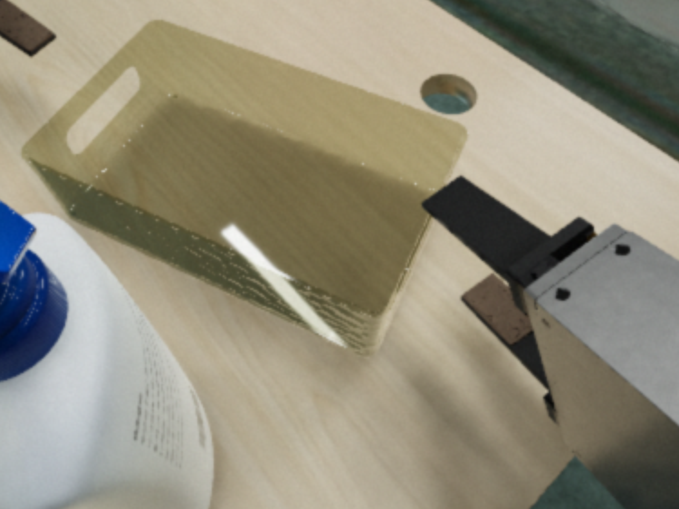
**How long is the translucent storage bin?
[A] 0.125 m [B] 0.273 m**
[B] 0.273 m

**I'm curious how wide the translucent storage bin is.
[A] 0.168 m [B] 0.344 m**
[A] 0.168 m

**From this vantage point, how far off is the translucent storage bin?
[A] 0.052 m [B] 0.407 m [C] 0.104 m [D] 0.205 m**
[B] 0.407 m

**depth of the white pump bottle @ column 46, row 424
[A] 0.073 m [B] 0.309 m [C] 0.151 m [D] 0.036 m**
[C] 0.151 m

